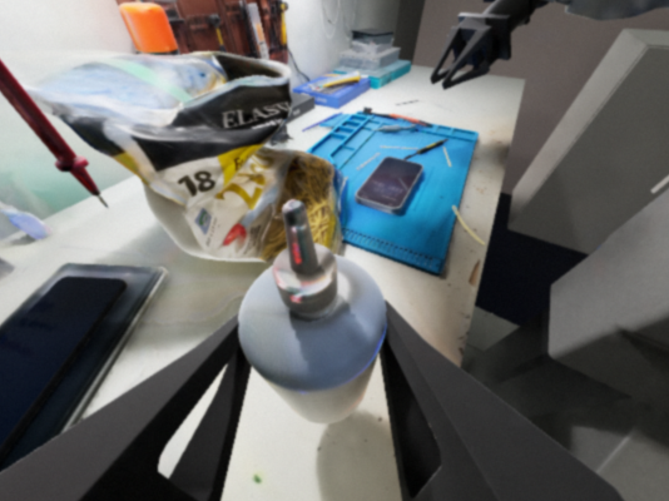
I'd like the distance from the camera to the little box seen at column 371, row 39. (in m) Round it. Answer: 0.77
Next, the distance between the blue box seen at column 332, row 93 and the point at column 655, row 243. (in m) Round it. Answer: 0.68
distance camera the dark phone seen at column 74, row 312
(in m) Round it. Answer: 0.23
